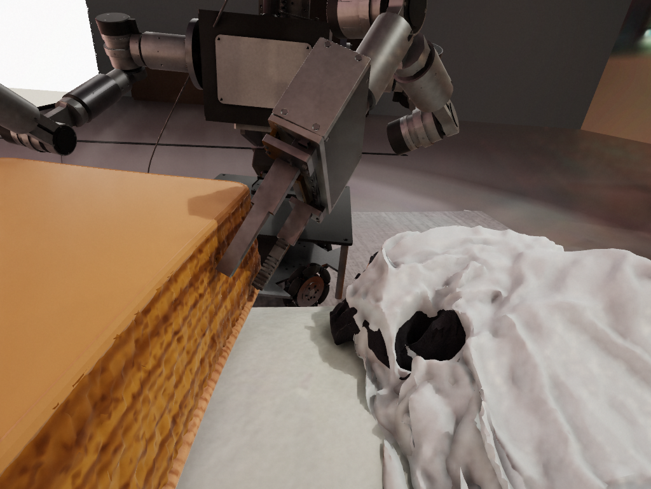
spatial distance the spot at pixel x=175, y=203 to the white clothes @ x=574, y=414 ... 0.335 m
depth offset the spot at pixel x=383, y=44 relative to the white clothes @ x=574, y=414 ... 0.086 m
range to the spot at pixel x=29, y=254 ... 0.196 m
